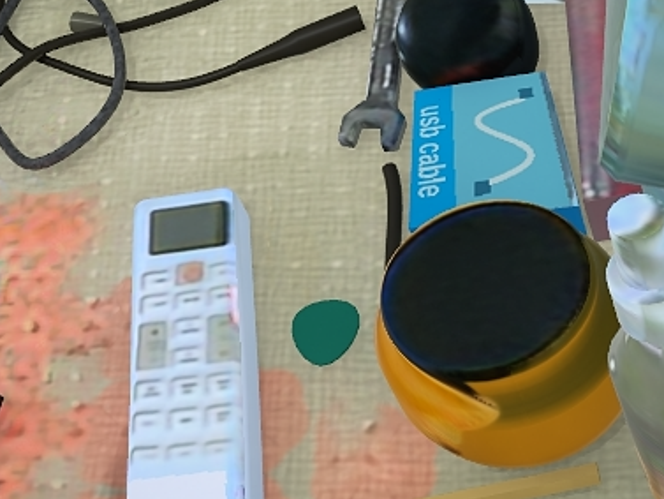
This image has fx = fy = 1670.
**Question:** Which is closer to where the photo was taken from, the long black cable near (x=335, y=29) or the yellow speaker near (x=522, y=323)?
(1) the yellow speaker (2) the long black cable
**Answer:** 1

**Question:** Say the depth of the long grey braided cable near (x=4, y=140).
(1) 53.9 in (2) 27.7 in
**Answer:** 2

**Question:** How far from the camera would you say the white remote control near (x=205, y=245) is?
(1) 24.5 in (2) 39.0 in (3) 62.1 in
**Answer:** 1

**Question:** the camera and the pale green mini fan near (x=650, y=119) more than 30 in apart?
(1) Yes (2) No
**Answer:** 2

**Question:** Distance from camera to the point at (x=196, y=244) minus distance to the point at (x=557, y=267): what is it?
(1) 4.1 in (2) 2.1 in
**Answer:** 1

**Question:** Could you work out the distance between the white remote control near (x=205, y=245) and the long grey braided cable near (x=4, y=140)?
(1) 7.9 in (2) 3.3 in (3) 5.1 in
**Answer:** 3

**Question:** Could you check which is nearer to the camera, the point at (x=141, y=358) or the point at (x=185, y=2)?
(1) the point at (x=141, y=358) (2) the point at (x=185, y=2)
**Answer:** 1

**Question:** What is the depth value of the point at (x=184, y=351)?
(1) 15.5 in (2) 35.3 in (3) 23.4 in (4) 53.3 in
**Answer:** 3

